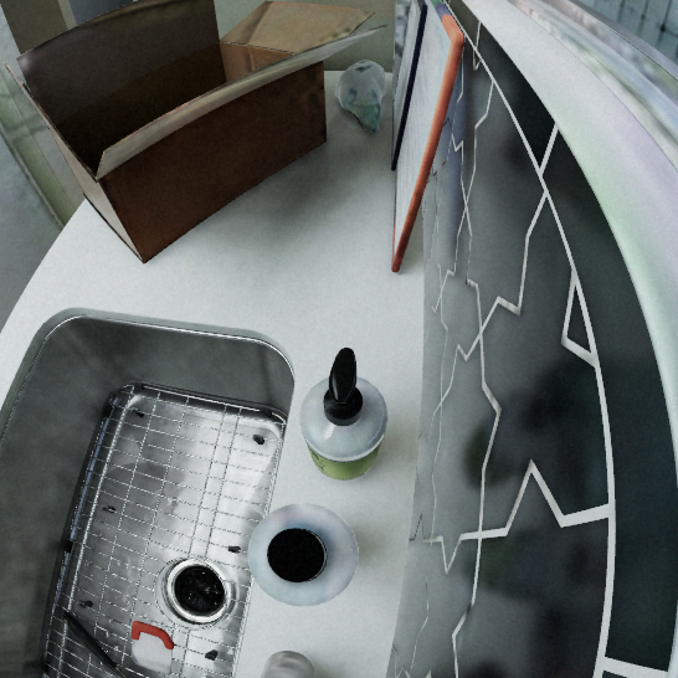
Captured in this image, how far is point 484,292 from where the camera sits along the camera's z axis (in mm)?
204

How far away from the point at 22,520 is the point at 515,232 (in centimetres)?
70.8

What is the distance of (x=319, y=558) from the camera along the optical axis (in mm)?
157

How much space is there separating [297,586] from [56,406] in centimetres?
55.0

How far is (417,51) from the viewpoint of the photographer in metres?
0.42

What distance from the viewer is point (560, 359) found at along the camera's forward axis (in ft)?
0.36

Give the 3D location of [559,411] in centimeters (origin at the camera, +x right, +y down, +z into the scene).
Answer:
(6.8, 2.3, 10.5)

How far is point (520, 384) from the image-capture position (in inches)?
5.54

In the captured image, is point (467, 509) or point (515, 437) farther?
point (467, 509)

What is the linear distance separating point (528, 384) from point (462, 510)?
3.74 inches

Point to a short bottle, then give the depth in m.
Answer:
[333, 441], 0.270 m

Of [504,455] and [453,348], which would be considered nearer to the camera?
[504,455]

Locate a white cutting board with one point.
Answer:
(425, 135)

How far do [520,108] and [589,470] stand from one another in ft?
0.48

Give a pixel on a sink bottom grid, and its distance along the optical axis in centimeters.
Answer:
(82, 604), 44.4 centimeters

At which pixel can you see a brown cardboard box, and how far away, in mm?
[180, 139], 432 mm

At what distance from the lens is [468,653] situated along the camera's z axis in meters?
0.12

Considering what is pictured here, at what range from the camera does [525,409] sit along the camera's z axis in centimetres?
13.2

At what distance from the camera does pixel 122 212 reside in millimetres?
434

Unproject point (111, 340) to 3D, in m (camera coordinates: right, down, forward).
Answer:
(-0.363, 0.010, 0.547)

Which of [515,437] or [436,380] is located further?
[436,380]
